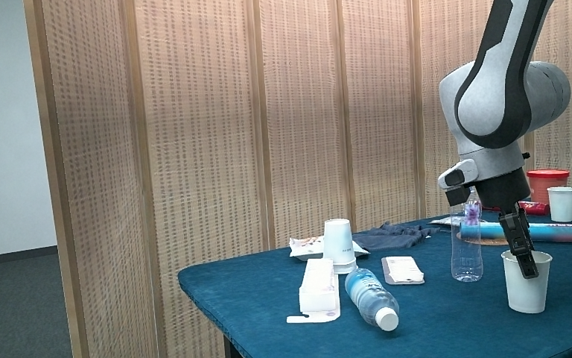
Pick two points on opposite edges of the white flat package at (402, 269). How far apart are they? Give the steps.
Physical span ≈ 7.1 cm
Edges: (383, 271), (419, 269)
Span in pixels = sqrt((419 - 383)^2 + (271 - 269)^2) = 36 px
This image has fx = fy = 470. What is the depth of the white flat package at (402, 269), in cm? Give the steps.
Distance = focal length * physical span / span in pixels = 470 * 7.1 / 36 = 92.7 cm
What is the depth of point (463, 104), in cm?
62.2
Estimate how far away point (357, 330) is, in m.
0.712
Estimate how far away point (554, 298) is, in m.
0.783
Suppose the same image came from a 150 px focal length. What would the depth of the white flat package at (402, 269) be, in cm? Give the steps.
Distance = focal length * physical span / span in pixels = 150 * 7.1 / 36 = 29.6 cm
